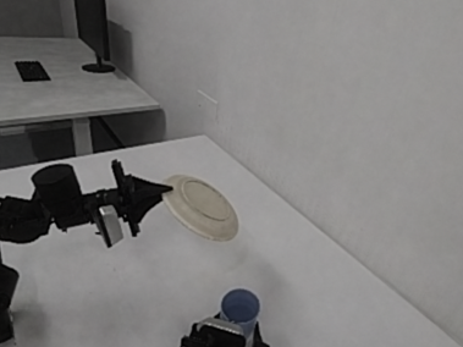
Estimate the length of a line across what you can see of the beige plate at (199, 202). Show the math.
Actual size ≈ 19.0 cm
Opposite edges: (168, 175), (232, 239)
Size in the image = sqrt((232 - 168)^2 + (239 - 175)^2) = 91 px
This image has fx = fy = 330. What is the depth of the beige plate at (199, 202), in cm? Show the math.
Distance = focal length * actual size / size in the image = 330 * 19.0 / 91 = 68.9 cm
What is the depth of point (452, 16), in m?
0.65
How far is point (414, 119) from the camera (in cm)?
75.4
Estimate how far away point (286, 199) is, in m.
1.18
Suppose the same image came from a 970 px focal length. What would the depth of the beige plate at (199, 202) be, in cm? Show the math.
Distance = focal length * actual size / size in the image = 970 * 19.0 / 91 = 202.5 cm
